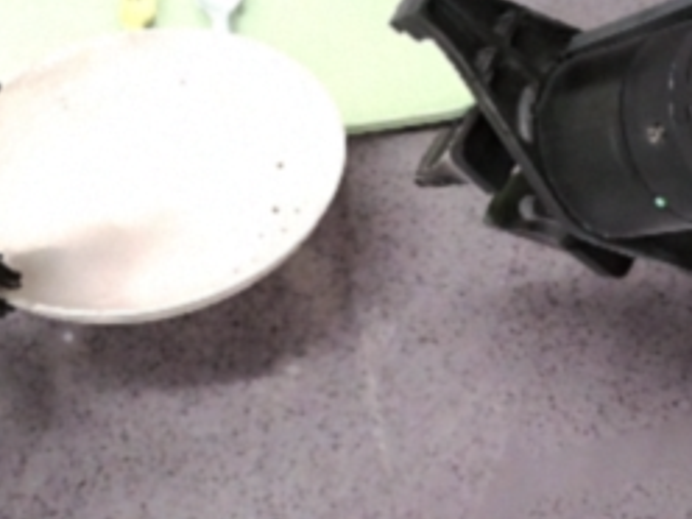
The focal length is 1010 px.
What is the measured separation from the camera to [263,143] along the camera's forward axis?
1.674 ft

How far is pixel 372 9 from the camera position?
0.664 meters

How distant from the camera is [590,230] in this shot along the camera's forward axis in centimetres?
31.3

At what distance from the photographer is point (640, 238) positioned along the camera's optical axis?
321 mm

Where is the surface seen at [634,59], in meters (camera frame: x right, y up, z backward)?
(0.080, 0.056, -0.280)

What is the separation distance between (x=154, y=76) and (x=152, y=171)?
0.229 feet

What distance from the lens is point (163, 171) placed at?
0.499 m

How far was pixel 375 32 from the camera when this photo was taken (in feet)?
2.130

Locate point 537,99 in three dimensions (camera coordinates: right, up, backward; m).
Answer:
(0.058, 0.049, -0.307)

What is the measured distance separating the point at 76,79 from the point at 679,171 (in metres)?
0.361

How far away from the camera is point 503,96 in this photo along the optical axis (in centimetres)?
30.7

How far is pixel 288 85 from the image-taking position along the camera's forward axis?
518 millimetres

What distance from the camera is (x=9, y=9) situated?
693mm

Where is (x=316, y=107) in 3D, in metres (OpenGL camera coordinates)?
(-0.015, 0.077, -0.503)
